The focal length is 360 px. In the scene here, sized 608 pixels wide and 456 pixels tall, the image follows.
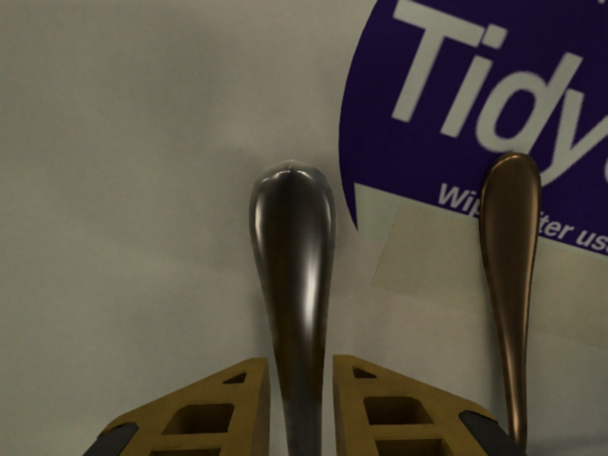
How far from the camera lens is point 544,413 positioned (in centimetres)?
14.0

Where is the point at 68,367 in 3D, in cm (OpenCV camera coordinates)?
(-8.3, 4.9, 12.8)

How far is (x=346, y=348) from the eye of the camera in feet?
0.410

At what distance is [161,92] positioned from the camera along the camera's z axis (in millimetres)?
89

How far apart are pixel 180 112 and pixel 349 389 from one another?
75 millimetres

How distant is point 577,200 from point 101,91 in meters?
0.128

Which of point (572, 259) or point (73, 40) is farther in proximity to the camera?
point (572, 259)

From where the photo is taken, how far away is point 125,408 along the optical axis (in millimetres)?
138

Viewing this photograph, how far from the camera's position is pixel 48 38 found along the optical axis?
0.083m

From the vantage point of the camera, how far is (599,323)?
120 mm

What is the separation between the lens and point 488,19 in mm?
82

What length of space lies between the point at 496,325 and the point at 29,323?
0.151m

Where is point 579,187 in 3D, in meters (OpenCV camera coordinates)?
(0.075, -0.011, 0.100)

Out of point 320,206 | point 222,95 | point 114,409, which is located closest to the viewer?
point 320,206

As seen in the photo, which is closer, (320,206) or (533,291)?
(320,206)

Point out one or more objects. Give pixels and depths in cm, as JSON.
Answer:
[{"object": "silver knife", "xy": [306, 197], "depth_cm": 6.6}, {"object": "copper spoon", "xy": [505, 214], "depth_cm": 10.1}]

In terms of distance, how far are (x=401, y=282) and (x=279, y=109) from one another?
2.48 inches

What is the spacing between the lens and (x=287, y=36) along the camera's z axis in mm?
83
